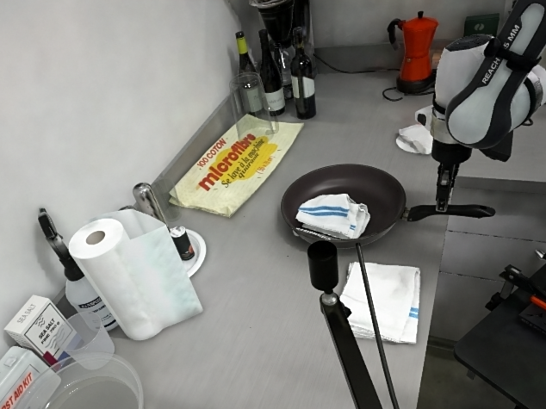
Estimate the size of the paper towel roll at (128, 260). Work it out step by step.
Real span: about 29.6 cm
Edge pixels: (105, 213), (162, 328)
Apparent span = sqrt((162 - 105)^2 + (328 - 213)^2) = 128 px
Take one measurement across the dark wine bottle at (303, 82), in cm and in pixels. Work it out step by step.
Real span: about 30.4 cm
Edge pixels: (297, 27), (307, 119)
Apparent span = sqrt((307 - 297)^2 + (119 - 27)^2) = 93 px
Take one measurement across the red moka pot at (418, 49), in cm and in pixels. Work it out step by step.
Real span: about 19.5 cm
Edge pixels: (410, 19), (427, 76)
Apparent span = sqrt((427 - 410)^2 + (76 - 19)^2) = 59 px
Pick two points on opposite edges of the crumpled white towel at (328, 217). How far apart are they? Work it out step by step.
Real span: about 18.6 cm
Edge pixels: (298, 219), (369, 215)
Apparent span = sqrt((369 - 298)^2 + (219 - 215)^2) = 71 px
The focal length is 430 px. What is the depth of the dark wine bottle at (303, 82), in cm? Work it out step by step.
Distance = focal length * real span / apparent span = 430 * 30.4 / 93 = 140.6 cm
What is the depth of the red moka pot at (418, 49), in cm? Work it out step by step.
Distance = focal length * real span / apparent span = 430 * 19.5 / 59 = 142.1 cm
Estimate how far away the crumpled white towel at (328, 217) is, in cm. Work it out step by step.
Distance = focal length * real span / apparent span = 430 * 18.6 / 71 = 112.6 cm
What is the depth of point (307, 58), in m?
1.401
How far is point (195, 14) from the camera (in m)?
1.344
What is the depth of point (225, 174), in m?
1.388
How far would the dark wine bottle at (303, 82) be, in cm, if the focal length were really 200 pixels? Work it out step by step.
Distance = focal length * real span / apparent span = 200 * 30.4 / 93 = 65.4 cm
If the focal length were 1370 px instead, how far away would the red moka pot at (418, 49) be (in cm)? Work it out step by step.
Distance = focal length * real span / apparent span = 1370 * 19.5 / 59 = 452.8 cm
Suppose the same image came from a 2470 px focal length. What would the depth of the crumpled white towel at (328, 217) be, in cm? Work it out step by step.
Distance = focal length * real span / apparent span = 2470 * 18.6 / 71 = 647.1 cm
